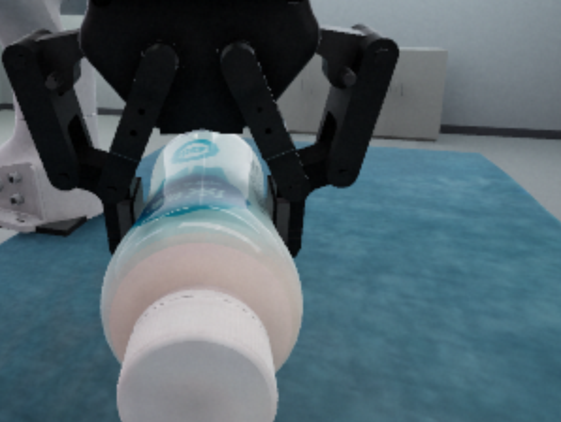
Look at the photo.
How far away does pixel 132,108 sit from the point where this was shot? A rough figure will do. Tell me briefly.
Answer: Its depth is about 14 cm.
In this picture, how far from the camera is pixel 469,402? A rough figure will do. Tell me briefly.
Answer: Roughly 37 cm from the viewpoint.
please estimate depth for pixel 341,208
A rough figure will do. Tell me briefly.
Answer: 69 cm.
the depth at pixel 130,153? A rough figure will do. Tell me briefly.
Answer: I'd estimate 15 cm.
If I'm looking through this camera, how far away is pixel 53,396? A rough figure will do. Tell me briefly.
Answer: Roughly 33 cm.
